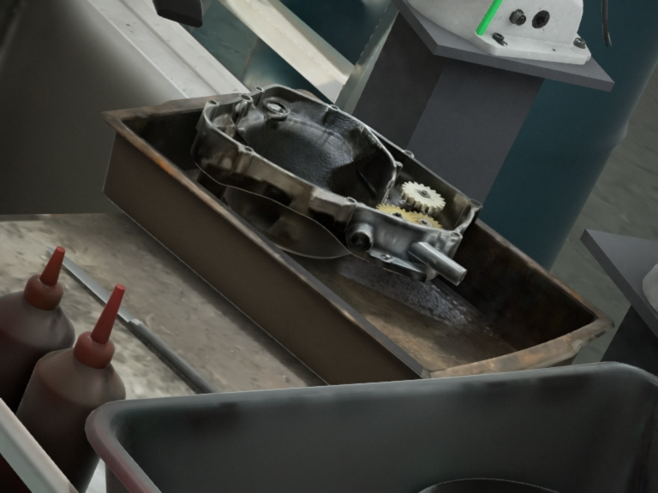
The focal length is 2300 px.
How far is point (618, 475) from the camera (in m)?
1.78
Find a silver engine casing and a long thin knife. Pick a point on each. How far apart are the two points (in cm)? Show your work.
Silver engine casing: at (347, 189), depth ~ 209.6 cm
Long thin knife: at (201, 382), depth ~ 175.6 cm
Difference across the image ~ 19.2 cm
Depth difference = 209.6 - 175.6 = 34.0 cm
Total distance = sqrt(difference across the image**2 + depth difference**2) = sqrt(19.2**2 + 34.0**2) = 39.0 cm
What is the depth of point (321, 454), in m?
1.57
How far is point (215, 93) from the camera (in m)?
2.25
